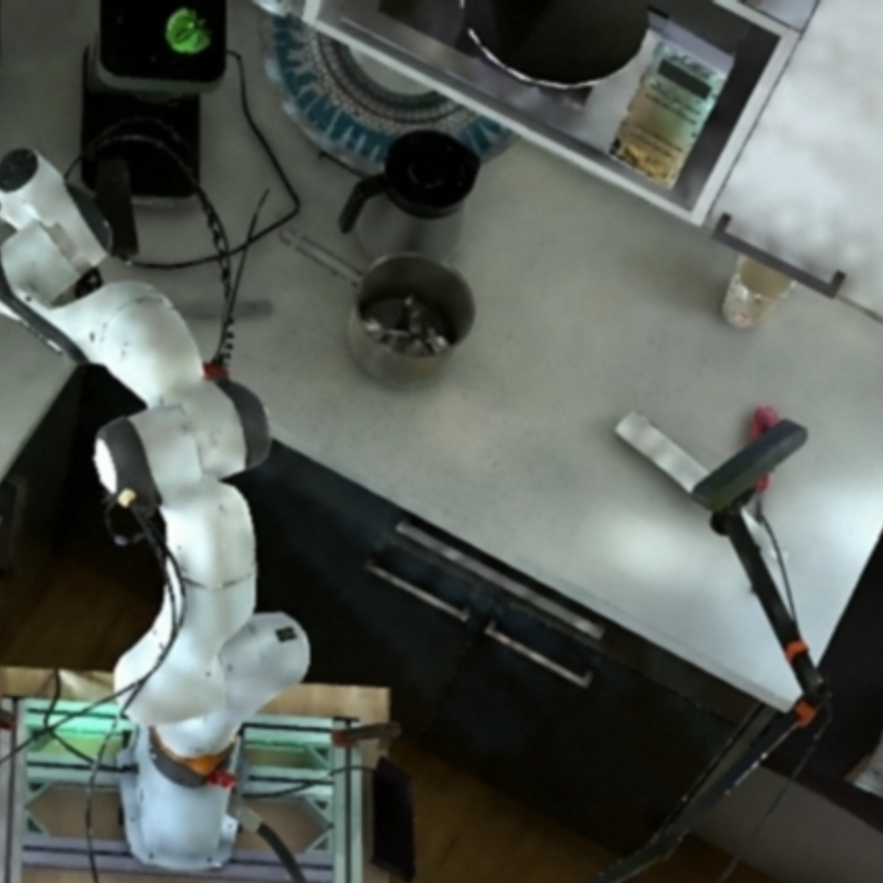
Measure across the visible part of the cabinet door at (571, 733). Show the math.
Physical size ≈ 39.7 cm
Edge pixels: (455, 672), (685, 794)
Size in pixels = √((685 - 455)² + (794 - 672)²) = 260 px
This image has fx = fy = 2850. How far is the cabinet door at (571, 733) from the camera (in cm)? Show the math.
Depth = focal length × physical size / size in pixels = 2850 × 39.7 / 260 = 435.2 cm
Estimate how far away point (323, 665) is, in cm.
463.1
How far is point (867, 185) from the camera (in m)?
3.43
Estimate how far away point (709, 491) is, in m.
3.42
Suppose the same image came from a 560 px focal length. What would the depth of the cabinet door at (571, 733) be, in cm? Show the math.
Depth = focal length × physical size / size in pixels = 560 × 39.7 / 260 = 85.5 cm
